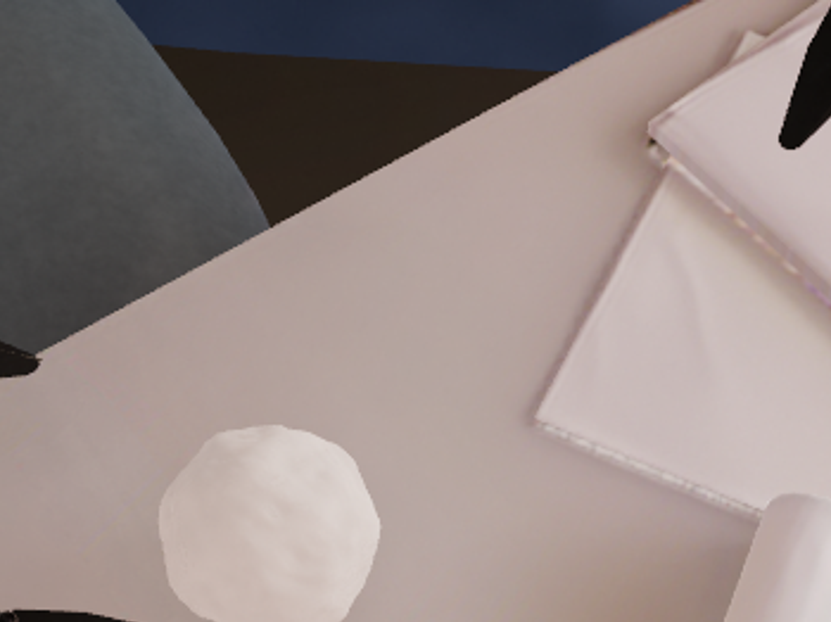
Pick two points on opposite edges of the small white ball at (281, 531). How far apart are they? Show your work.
Actual size ≈ 6.9 cm
Edges: (159, 531), (379, 531)
Apparent size = 379 - 159 = 220 px
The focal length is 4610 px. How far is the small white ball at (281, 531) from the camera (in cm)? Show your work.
Distance from the camera = focal length × actual size / apparent size = 4610 × 6.9 / 220 = 144.6 cm
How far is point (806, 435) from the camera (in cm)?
150.8
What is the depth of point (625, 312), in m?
1.532
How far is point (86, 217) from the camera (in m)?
1.778
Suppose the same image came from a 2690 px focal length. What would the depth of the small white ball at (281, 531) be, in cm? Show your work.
Distance from the camera = focal length × actual size / apparent size = 2690 × 6.9 / 220 = 84.4 cm
